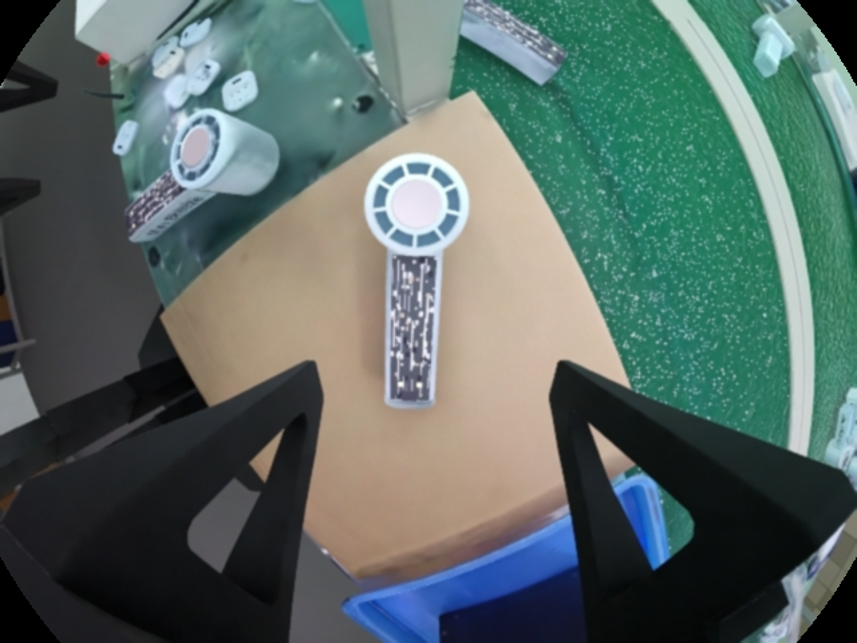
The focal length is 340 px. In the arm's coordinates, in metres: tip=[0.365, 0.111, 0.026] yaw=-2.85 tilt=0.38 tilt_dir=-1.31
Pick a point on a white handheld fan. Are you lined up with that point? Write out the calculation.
White handheld fan: at (423, 202)
Where the gripper would land: (430, 325)
Offset right in the image ≈ -0.004 m
Offset up in the image ≈ 0.064 m
Image right, in the arm's axes = (cos(yaw), sin(yaw)) = (cos(-2.85), sin(-2.85)) = (-0.958, -0.287)
Image up, in the arm's axes = (-sin(yaw), cos(yaw)) = (0.287, -0.958)
Move = offset right × image right + offset up × image up = -0.004 × (-0.958, -0.287) + 0.064 × (0.287, -0.958) = (0.022, -0.060) m
New position = tip + move = (0.365, 0.111) + (0.022, -0.060) = (0.387, 0.051) m
Distance to move = √(0.022² + (-0.060)²) = 0.064 m
Lined up (within 0.02 m)? 0.064 ≥ 0.02, so no
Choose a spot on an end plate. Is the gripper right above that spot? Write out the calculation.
End plate: at (122, 137)
Where the gripper would land: (430, 325)
Offset right in the image ≈ -0.310 m
Offset up in the image ≈ 0.186 m
Image right, in the arm's axes = (cos(yaw), sin(yaw)) = (cos(-2.85), sin(-2.85)) = (-0.958, -0.287)
Image up, in the arm's axes = (-sin(yaw), cos(yaw)) = (0.287, -0.958)
Move = offset right × image right + offset up × image up = -0.310 × (-0.958, -0.287) + 0.186 × (0.287, -0.958) = (0.350, -0.089) m
New position = tip + move = (0.365, 0.111) + (0.350, -0.089) = (0.715, 0.022) m
Distance to move = √(0.350² + (-0.089)²) = 0.361 m
Lined up (within 0.02 m)? 0.361 ≥ 0.02, so no
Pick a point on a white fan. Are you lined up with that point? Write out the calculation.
White fan: at (245, 153)
Where the gripper would land: (430, 325)
Offset right in the image ≈ -0.115 m
Offset up in the image ≈ 0.110 m
Image right, in the arm's axes = (cos(yaw), sin(yaw)) = (cos(-2.85), sin(-2.85)) = (-0.958, -0.287)
Image up, in the arm's axes = (-sin(yaw), cos(yaw)) = (0.287, -0.958)
Move = offset right × image right + offset up × image up = -0.115 × (-0.958, -0.287) + 0.110 × (0.287, -0.958) = (0.142, -0.072) m
New position = tip + move = (0.365, 0.111) + (0.142, -0.072) = (0.507, 0.039) m
Distance to move = √(0.142² + (-0.072)²) = 0.159 m
Lined up (within 0.02 m)? 0.159 ≥ 0.02, so no
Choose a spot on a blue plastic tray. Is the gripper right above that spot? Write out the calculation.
Blue plastic tray: at (380, 610)
Where the gripper would land: (430, 325)
Offset right in the image ≈ -0.054 m
Offset up in the image ≈ -0.323 m
Image right, in the arm's axes = (cos(yaw), sin(yaw)) = (cos(-2.85), sin(-2.85)) = (-0.958, -0.287)
Image up, in the arm's axes = (-sin(yaw), cos(yaw)) = (0.287, -0.958)
Move = offset right × image right + offset up × image up = -0.054 × (-0.958, -0.287) + (-0.323) × (0.287, -0.958) = (-0.041, 0.325) m
New position = tip + move = (0.365, 0.111) + (-0.041, 0.325) = (0.324, 0.436) m
Distance to move = √((-0.041)² + 0.325²) = 0.328 m
Lined up (within 0.02 m)? 0.328 ≥ 0.02, so no
